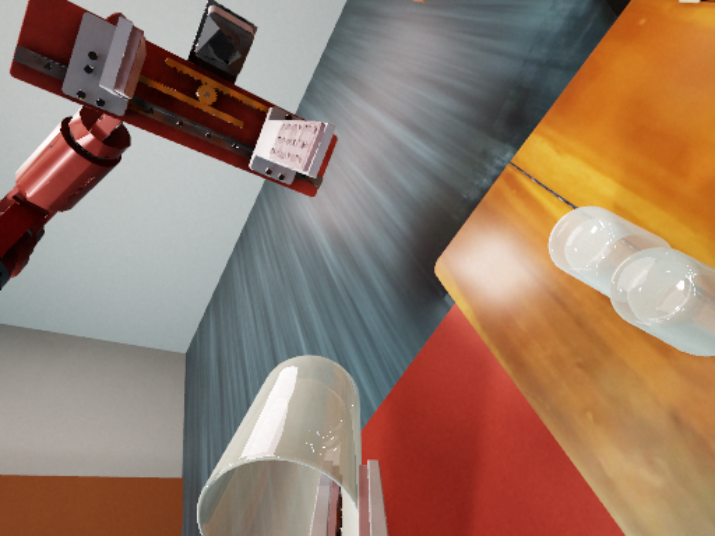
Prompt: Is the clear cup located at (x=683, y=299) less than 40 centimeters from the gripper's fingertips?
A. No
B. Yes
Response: B

